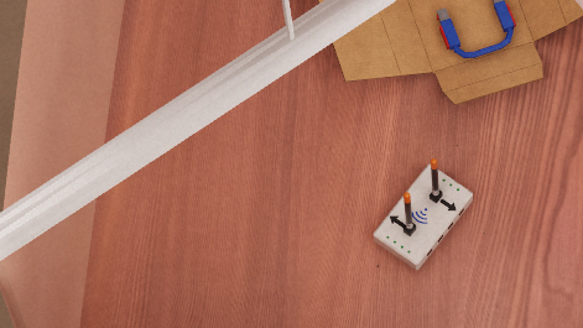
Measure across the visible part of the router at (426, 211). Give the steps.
True size ~ 13.2 cm
Endpoints: (393, 254), (452, 179)
Apparent size = sqrt((452 - 393)**2 + (254 - 179)**2) = 95 px
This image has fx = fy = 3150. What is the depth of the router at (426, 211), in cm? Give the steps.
Distance from the camera = focal length * true size / apparent size = 3150 * 13.2 / 95 = 437.7 cm
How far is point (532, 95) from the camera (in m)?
4.388
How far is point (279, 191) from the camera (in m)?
4.355
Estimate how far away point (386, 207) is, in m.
4.335
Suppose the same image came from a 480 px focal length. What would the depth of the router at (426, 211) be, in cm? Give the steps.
Distance from the camera = focal length * true size / apparent size = 480 * 13.2 / 95 = 66.7 cm
